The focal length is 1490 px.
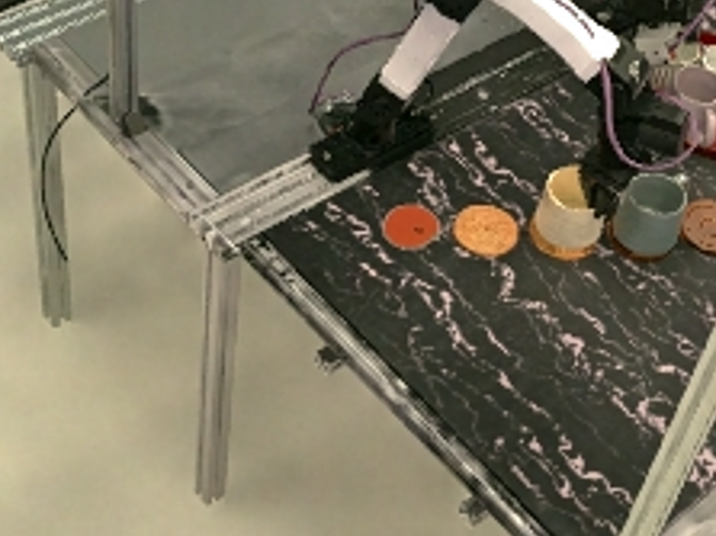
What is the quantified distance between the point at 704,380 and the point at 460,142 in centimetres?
102.0

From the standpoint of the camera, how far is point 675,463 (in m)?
1.488

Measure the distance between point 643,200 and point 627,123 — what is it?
28.9 centimetres

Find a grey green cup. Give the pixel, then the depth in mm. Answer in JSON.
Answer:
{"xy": [650, 235], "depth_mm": 2192}

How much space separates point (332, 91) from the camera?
2404 mm

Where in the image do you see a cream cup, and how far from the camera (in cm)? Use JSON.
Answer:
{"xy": [566, 200], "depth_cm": 226.9}

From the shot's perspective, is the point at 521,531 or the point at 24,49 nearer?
the point at 521,531

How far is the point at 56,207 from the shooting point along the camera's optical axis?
2758mm

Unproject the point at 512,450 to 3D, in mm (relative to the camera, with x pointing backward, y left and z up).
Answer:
(-2002, -206, -246)

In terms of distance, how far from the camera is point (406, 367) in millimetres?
2073

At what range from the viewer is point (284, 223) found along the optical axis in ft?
7.275

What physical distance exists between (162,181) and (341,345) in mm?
383

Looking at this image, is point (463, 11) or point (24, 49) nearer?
point (463, 11)

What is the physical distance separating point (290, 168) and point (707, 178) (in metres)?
0.669

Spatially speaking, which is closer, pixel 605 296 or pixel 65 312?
pixel 605 296

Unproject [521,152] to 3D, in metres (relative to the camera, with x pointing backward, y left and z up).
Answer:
(-2.359, -0.259, 0.184)

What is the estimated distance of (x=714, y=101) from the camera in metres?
2.425

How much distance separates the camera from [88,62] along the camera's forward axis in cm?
238.8

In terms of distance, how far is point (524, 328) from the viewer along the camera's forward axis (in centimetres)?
213.4
